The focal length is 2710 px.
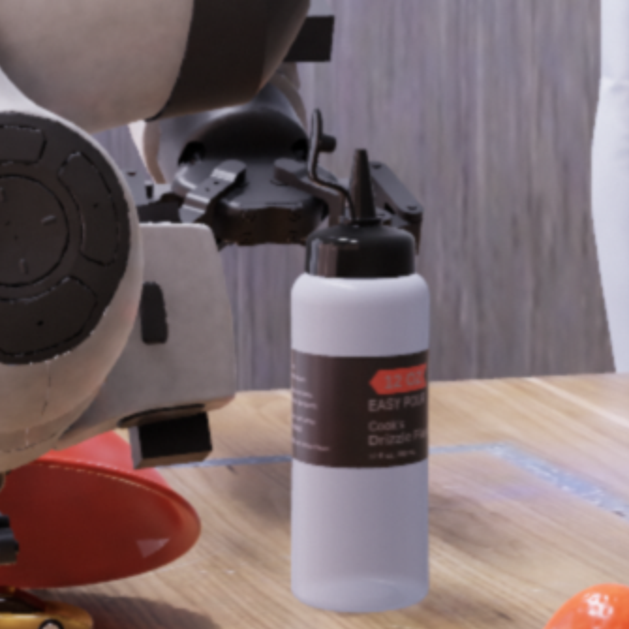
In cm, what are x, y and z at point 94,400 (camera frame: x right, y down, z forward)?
(-7.3, 2.9, 90.4)

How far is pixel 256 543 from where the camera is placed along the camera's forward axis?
4.286 ft

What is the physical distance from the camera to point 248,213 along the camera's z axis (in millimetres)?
1304

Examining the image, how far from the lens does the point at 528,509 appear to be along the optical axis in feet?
4.529

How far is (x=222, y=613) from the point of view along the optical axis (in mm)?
1176

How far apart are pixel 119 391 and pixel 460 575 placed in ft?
1.215

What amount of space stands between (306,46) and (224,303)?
1.444ft

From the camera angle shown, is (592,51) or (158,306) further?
(592,51)

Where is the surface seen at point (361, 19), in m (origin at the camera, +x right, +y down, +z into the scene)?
(0.051, -0.324, 2.967)

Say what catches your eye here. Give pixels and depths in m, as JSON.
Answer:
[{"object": "white bottle", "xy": [359, 440], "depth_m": 1.159}, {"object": "yellow toy car", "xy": [29, 616], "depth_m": 1.125}]

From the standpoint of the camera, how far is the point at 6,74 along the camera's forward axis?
82.2 cm

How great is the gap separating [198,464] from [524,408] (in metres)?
0.260

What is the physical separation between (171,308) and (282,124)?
434mm

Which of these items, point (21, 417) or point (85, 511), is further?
point (85, 511)

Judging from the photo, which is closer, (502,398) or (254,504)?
(254,504)

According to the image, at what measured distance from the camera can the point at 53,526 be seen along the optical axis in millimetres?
1202

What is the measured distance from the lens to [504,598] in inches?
47.26

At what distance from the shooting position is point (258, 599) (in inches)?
47.17
